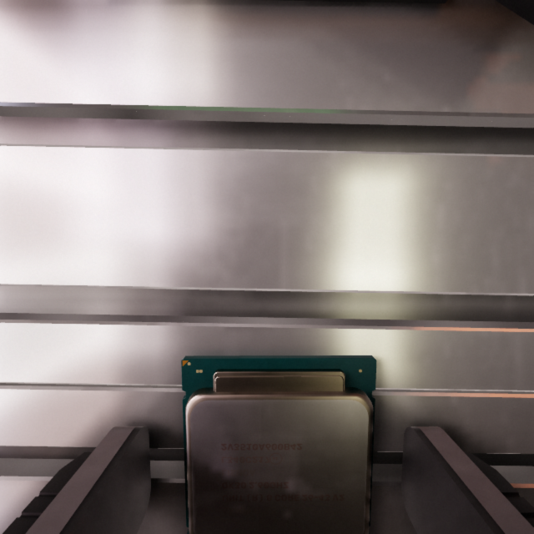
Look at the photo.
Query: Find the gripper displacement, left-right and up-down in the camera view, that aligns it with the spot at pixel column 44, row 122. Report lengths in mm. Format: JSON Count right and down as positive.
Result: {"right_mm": -60, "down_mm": -84}
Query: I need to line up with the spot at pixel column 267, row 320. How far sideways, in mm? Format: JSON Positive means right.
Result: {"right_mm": -2}
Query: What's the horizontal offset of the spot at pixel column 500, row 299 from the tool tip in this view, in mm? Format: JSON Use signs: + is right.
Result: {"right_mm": 62}
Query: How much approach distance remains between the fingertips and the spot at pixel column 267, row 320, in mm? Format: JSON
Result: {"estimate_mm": 6}
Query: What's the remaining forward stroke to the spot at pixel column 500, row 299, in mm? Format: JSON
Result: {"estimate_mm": 15}
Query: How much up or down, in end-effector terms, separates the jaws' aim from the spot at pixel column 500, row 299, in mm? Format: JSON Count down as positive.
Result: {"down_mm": -37}
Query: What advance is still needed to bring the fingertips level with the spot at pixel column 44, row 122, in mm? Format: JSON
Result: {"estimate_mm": 15}
